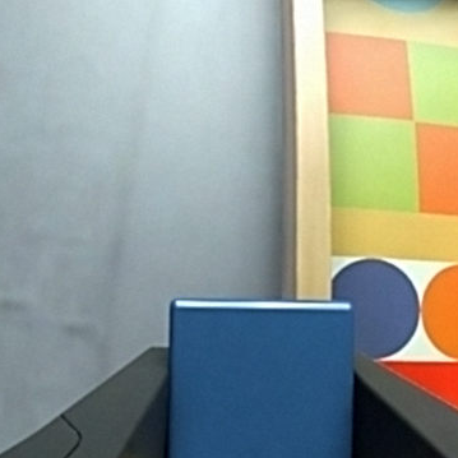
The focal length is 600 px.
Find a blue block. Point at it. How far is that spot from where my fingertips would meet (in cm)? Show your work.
Where the fingertips would meet: pixel (247, 376), depth ~ 10.9 cm
Blue block: pixel (292, 360), depth ~ 9.2 cm
Forward = object depth - fingertip depth = 9.2 - 10.9 = -1.7 cm
Right of the fingertips ~ 0.6 cm
Down from the fingertips ~ -0.4 cm
Straight-line distance = sqrt(forward**2 + right**2 + down**2) = sqrt((-1.7)**2 + 0.6**2 + (-0.4)**2) = 1.8 cm
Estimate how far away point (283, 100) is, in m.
0.18
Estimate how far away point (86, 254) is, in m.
0.18
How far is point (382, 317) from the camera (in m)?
0.17
